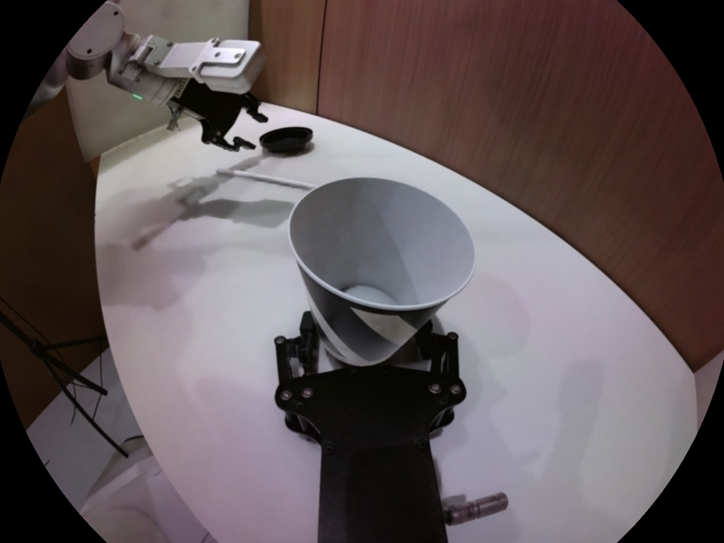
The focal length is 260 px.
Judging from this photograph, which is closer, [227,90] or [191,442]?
[191,442]

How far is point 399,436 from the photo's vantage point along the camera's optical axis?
0.288 feet

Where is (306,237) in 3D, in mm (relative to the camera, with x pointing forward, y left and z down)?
(134, 30, -18)

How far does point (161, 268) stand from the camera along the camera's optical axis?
0.192 metres

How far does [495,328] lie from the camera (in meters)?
0.195

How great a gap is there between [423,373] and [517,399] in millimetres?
107

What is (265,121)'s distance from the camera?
0.308 m

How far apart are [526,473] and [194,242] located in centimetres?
34.7

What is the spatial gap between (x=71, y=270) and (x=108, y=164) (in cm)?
43.7

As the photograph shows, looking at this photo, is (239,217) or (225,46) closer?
(225,46)

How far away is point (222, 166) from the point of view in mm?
325

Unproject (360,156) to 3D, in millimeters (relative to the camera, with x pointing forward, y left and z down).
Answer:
(378, 3, -182)

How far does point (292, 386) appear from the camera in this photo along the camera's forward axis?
0.359 feet

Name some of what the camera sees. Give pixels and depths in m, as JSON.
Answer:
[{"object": "long thin white tube", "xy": [233, 172], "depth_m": 0.301}]

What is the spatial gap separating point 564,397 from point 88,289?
3.838ft

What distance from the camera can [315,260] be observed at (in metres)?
0.155

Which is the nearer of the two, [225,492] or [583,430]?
[225,492]

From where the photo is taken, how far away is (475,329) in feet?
0.634
